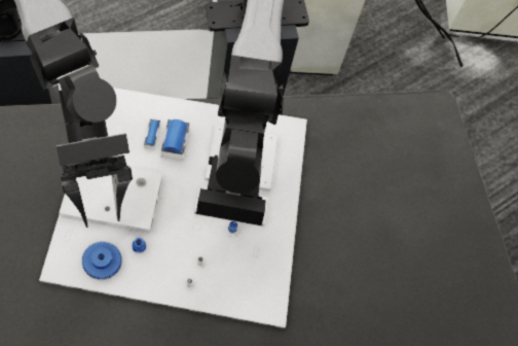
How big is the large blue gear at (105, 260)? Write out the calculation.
Physical size ≈ 6.2 cm
Endpoints: (82, 260), (122, 260)
Size in the image = 122 − 82 = 40 px
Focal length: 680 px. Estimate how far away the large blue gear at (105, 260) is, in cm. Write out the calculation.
Distance from the camera = focal length × physical size ÷ size in the image = 680 × 6.2 ÷ 40 = 105.4 cm
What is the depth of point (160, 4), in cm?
237.4
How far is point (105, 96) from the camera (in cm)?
87.6
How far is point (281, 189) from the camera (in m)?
1.149
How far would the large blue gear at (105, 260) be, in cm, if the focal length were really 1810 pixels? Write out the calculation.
Distance from the camera = focal length × physical size ÷ size in the image = 1810 × 6.2 ÷ 40 = 280.6 cm
